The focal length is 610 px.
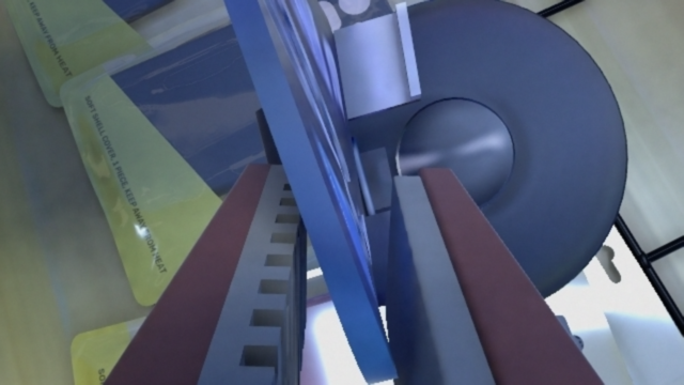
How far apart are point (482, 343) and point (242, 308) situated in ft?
0.051

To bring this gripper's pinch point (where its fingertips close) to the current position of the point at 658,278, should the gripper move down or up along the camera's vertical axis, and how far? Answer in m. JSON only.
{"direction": "down", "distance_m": 0.030}

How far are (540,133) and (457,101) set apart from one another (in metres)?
0.024

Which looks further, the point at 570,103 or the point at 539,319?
the point at 570,103

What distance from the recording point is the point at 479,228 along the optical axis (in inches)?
2.13

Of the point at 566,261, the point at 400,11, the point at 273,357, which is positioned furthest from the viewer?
the point at 566,261

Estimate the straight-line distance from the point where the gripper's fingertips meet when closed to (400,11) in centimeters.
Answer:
6.2

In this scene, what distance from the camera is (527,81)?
167 millimetres

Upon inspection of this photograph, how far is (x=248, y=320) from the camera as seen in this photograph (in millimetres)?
39

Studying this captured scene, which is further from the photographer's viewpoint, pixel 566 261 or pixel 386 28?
pixel 566 261

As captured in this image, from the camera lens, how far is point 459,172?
0.166 m

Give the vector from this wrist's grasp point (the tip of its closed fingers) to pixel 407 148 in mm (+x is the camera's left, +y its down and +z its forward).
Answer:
(-18, -18, 97)

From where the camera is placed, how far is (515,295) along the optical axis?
43 millimetres

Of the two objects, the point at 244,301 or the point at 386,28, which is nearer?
the point at 244,301

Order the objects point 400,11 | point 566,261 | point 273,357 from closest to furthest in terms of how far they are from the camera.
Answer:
point 273,357 → point 400,11 → point 566,261

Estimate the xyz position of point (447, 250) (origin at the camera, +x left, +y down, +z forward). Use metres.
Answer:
(-0.009, 0.005, 0.051)

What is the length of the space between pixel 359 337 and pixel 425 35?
0.464 feet

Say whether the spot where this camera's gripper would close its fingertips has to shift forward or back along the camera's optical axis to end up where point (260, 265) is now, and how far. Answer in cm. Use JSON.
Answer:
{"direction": "back", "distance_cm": 2.7}

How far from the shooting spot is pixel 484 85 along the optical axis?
0.554ft

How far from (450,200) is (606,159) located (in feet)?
0.387

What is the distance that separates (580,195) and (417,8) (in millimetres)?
69

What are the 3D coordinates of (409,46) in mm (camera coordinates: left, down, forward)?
(-13, -28, 117)

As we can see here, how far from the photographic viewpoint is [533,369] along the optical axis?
1.39 inches

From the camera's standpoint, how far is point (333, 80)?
10.4 cm

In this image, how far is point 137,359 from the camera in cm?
3.5

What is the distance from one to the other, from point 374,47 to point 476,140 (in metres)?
0.055

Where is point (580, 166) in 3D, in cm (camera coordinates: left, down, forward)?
(-6.4, -0.7, 16.3)
